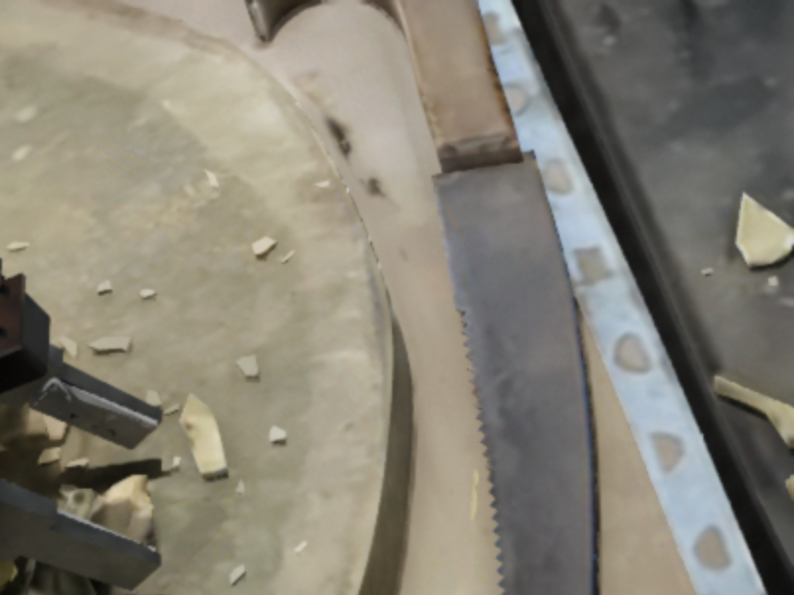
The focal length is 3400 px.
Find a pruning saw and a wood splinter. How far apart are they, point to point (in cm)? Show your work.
Pruning saw: at (517, 379), depth ≈ 108.2 cm
Wood splinter: at (199, 440), depth ≈ 106.4 cm
Offset across the image ≈ 10.3 cm
Depth offset = 108.2 - 106.4 = 1.8 cm
Straight-line distance = √(offset across the image² + depth offset²) = √(10.3² + 1.8²) = 10.5 cm
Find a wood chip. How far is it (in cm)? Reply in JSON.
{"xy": [773, 237], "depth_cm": 111.0}
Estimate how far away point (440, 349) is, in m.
1.111
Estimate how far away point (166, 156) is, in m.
1.155
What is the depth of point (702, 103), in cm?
116.3
